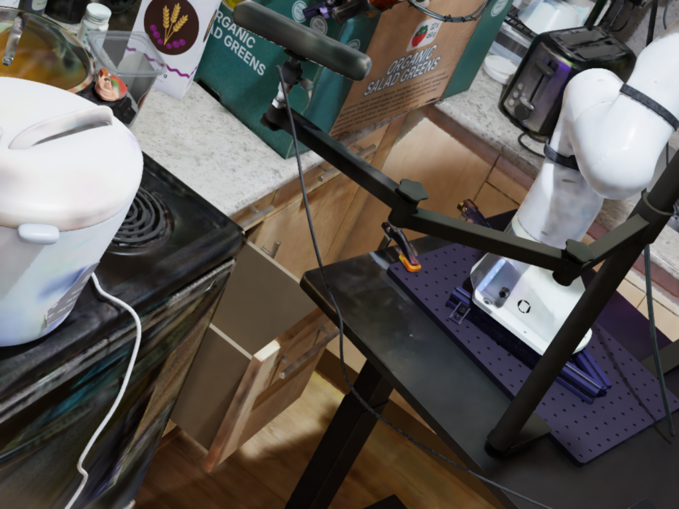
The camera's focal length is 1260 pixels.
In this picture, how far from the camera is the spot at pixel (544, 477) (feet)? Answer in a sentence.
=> In camera coordinates, the spot at pixel (544, 477) has a depth of 6.1 feet.
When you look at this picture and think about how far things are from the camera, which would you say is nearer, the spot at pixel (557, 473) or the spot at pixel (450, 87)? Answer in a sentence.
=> The spot at pixel (557, 473) and the spot at pixel (450, 87) differ in depth, and the closer of them is the spot at pixel (557, 473).
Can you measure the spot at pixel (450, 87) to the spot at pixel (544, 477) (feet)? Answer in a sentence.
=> The straight-line distance between the spot at pixel (450, 87) and the spot at pixel (544, 477) is 3.2 feet.
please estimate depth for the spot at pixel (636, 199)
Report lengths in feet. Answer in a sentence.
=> Relative to the camera, the spot at pixel (636, 199) sits at a depth of 9.7 feet.
